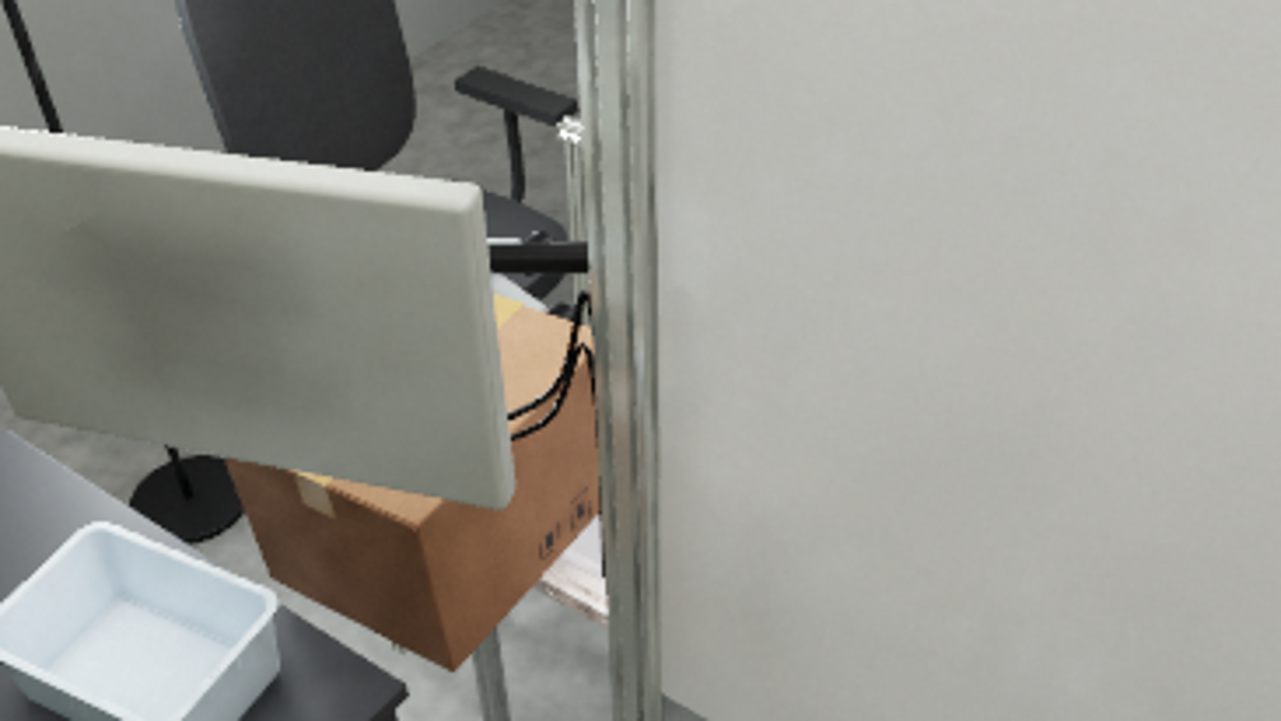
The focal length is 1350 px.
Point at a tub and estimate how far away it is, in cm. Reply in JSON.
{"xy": [166, 670], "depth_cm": 163.2}
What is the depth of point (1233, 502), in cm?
94.2
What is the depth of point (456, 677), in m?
2.541
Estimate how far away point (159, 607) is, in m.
1.688
